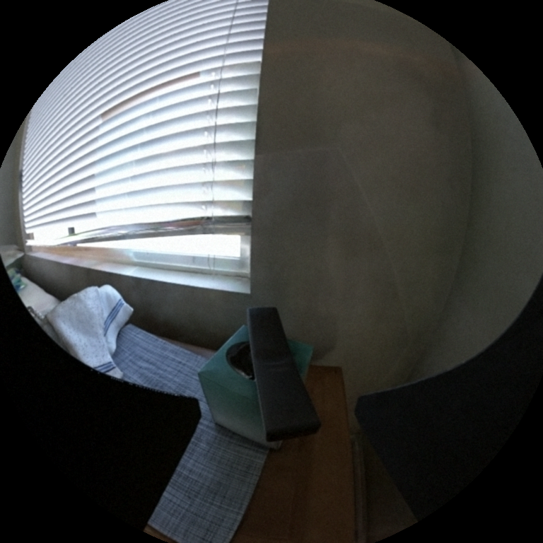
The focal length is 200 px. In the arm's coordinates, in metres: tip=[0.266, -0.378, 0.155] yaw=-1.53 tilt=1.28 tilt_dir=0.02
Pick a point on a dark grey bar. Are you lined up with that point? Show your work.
Dark grey bar: at (279, 415)
Going straight down, the gripper lands at: (265, 482)
Offset right in the picture ≈ 0.008 m
Offset up in the picture ≈ 0.037 m
Picture right, in the arm's axes = (cos(yaw), sin(yaw)) = (cos(-1.53), sin(-1.53)) = (0.041, -0.999)
Picture up, in the arm's axes = (-sin(yaw), cos(yaw)) = (0.999, 0.041)
Move = offset right * picture right + offset up * picture up = 0.008 * (0.041, -0.999) + 0.037 * (0.999, 0.041) = (0.037, -0.006) m
New position = tip + move = (0.266, -0.378) + (0.037, -0.006) = (0.303, -0.384) m
Distance to move = sqrt(0.037^2 + (-0.006)^2) = 0.037 m
Lined up (within 0.02 m)? 0.037 >= 0.02, so no
